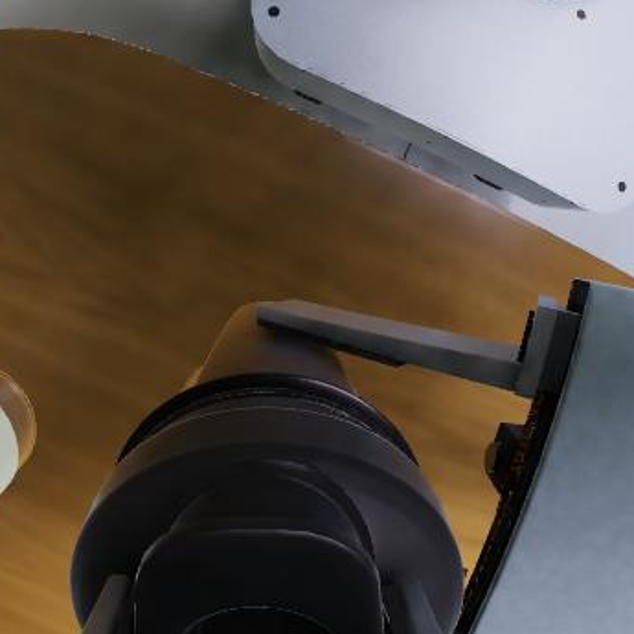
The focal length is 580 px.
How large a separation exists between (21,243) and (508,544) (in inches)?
11.84

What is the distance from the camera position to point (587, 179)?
59.0cm

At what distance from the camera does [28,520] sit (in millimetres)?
359

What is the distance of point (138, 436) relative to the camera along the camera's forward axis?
147 millimetres

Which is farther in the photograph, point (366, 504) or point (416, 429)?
point (416, 429)

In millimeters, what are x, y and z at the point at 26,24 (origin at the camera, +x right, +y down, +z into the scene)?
(-490, -483, 808)

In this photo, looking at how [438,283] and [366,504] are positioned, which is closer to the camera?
[366,504]

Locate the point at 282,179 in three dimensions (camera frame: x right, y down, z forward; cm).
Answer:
(-1.9, -7.7, 31.9)

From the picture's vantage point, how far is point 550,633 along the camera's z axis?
163 millimetres

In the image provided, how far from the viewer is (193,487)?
4.03 inches

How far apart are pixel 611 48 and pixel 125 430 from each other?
0.625 meters

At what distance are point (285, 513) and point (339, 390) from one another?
0.196 ft

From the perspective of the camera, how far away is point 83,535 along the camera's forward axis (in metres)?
0.108

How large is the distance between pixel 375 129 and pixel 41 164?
0.675m

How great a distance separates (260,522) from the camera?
0.239 ft

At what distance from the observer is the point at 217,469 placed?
103 mm

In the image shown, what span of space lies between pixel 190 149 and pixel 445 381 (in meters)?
0.205

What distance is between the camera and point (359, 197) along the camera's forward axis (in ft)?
1.064

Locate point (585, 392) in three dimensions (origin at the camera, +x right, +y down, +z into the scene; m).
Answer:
(0.076, 0.023, 0.153)

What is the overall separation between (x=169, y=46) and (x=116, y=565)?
0.900 meters
